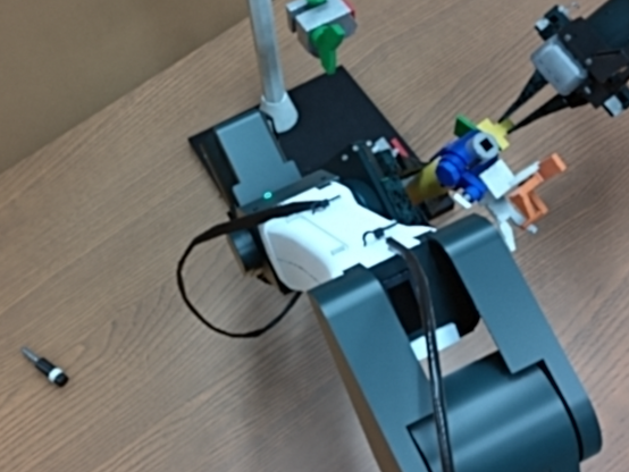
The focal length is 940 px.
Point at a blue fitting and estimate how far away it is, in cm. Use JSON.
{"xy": [475, 190], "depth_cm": 74.4}
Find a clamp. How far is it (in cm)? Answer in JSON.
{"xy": [334, 5], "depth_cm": 75.6}
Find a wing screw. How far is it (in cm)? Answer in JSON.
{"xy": [324, 34], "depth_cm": 74.4}
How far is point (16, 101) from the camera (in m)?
1.037
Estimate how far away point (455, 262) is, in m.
0.431
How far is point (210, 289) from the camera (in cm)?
96.1
